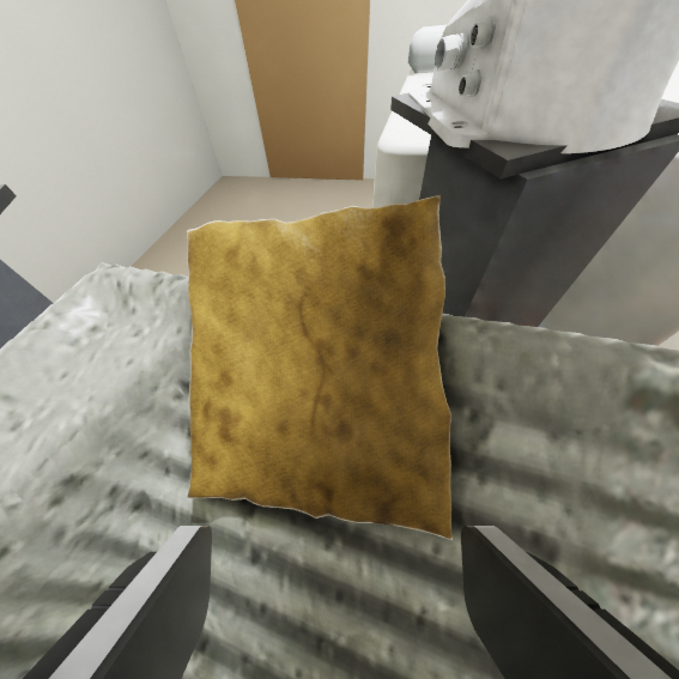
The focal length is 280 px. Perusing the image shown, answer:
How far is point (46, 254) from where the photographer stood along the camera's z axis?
1.258m

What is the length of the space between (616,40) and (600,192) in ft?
0.353

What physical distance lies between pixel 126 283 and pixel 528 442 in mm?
212

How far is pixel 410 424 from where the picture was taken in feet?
0.373

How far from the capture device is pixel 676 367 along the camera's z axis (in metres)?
0.111

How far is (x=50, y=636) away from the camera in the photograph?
120 mm

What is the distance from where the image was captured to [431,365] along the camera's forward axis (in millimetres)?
114

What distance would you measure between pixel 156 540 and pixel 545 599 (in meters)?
0.177

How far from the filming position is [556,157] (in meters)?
0.232

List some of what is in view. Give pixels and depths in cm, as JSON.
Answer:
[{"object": "brown sponge", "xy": [353, 346], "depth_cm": 11.9}]

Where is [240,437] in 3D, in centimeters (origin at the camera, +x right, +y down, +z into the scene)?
(-4.7, 4.4, 12.5)

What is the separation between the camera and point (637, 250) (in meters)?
0.473

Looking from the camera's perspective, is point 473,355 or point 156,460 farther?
point 156,460

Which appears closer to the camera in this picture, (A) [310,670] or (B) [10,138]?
(A) [310,670]

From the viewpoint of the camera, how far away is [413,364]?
0.114 metres

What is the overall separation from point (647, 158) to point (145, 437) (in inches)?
16.26

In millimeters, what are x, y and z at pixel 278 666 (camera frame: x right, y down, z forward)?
(-31, 151, 133)

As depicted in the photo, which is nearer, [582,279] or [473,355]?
[473,355]
